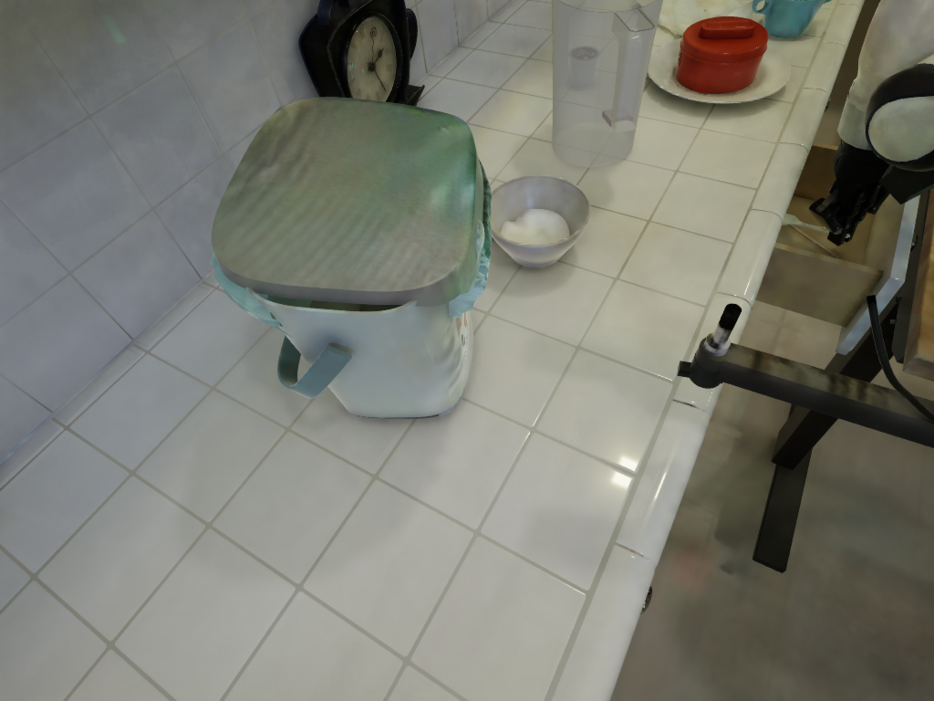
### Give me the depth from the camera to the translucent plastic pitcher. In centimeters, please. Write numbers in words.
Sixty-five centimetres

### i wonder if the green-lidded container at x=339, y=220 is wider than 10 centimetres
Yep

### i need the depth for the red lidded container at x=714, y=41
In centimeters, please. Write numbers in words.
Eighty-one centimetres

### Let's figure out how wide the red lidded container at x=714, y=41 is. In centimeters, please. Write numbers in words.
Twelve centimetres

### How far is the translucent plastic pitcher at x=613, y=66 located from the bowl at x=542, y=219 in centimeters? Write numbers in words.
Nineteen centimetres

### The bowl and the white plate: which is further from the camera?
The white plate

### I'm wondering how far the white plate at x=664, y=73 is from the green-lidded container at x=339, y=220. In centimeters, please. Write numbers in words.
Seventy-two centimetres

